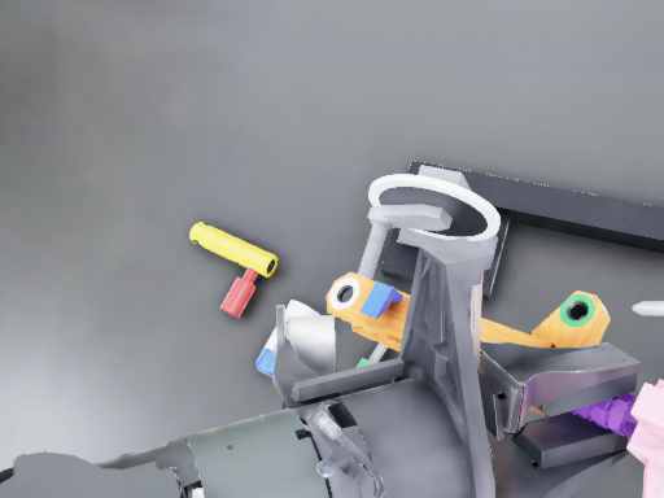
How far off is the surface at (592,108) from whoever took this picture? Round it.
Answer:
23 inches
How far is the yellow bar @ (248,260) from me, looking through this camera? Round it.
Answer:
23 inches
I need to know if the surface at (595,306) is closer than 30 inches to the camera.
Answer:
yep
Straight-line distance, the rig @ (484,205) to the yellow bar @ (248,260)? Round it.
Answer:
8 inches
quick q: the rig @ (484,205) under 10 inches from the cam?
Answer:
nope
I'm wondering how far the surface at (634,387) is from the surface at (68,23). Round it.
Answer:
25 inches
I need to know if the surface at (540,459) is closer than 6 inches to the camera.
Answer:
nope
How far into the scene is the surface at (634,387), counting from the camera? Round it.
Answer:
12 inches
